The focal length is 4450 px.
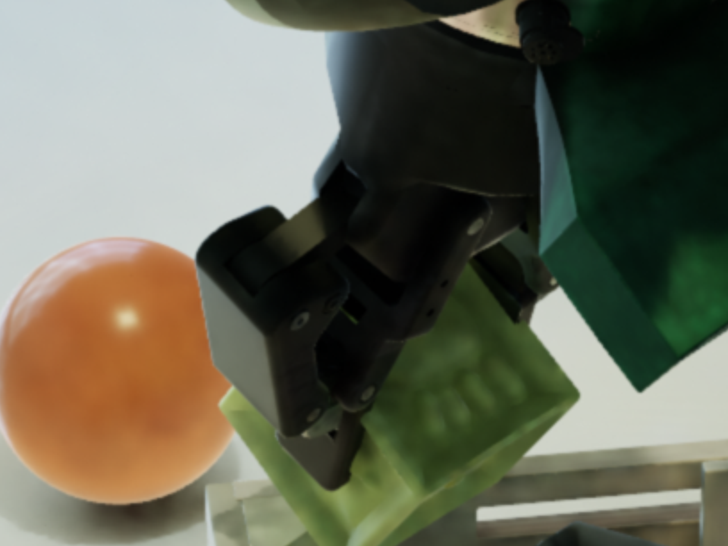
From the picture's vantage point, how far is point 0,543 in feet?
3.951

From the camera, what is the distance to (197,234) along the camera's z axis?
133.8 cm

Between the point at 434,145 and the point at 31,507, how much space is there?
0.298 m

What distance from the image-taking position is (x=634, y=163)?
2.950 feet

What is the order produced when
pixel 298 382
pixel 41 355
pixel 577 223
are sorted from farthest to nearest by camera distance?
pixel 41 355
pixel 298 382
pixel 577 223

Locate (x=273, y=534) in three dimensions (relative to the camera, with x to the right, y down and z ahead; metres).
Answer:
(-0.022, 0.065, 1.112)

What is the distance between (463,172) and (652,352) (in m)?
0.087

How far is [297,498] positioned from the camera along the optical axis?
108.6cm

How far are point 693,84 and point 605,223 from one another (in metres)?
0.045

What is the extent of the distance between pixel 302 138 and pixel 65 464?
228mm

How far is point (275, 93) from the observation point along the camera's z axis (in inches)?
55.48

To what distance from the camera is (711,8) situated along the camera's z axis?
36.79 inches

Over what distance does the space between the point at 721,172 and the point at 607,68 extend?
0.035m

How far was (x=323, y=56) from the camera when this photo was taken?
4.689 ft

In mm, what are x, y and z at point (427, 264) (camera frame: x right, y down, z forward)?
(14, -2, 1000)

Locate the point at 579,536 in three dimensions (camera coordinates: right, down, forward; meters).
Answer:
(0.053, 0.065, 1.104)

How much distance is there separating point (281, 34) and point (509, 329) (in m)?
0.386

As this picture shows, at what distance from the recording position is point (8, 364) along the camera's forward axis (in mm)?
1187

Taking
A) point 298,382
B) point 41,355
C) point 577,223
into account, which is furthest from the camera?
point 41,355

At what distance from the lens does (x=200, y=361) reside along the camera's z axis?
1.182m

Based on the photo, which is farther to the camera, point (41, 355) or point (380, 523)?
point (41, 355)

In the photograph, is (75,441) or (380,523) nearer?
(380,523)
